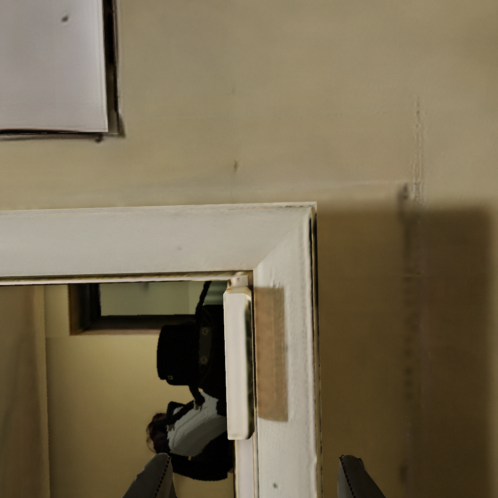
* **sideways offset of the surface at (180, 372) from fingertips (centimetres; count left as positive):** 3.2
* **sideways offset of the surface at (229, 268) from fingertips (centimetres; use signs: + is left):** 1.1
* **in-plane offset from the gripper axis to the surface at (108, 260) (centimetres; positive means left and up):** 5.9, 2.9
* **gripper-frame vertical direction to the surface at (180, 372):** down
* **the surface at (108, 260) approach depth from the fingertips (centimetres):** 6.7
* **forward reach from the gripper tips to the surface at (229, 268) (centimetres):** 6.8
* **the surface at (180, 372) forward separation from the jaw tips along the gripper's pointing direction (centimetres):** 5.8
